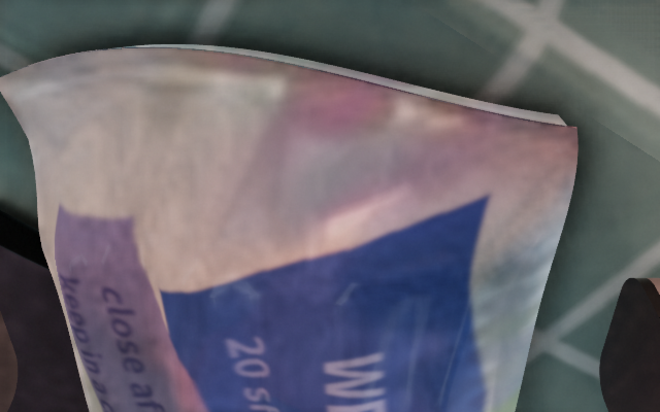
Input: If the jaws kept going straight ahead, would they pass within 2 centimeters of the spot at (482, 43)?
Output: No
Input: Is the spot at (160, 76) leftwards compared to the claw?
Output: Yes
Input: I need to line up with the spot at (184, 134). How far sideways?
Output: 1.7 centimeters left.
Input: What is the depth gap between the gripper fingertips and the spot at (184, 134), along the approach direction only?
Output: 0.7 centimeters ahead.
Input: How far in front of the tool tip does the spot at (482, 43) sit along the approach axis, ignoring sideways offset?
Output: I'd say 1.4 centimeters.
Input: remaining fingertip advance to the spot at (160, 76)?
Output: It's 1.2 centimeters.
